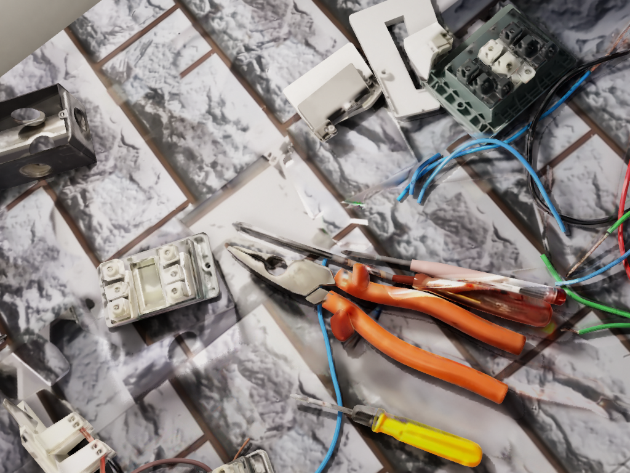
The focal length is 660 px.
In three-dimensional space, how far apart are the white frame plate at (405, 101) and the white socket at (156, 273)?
approx. 9.2 inches
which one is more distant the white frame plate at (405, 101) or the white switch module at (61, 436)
the white frame plate
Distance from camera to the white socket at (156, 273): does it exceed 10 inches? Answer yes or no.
yes
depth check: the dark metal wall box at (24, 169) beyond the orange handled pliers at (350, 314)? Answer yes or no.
yes
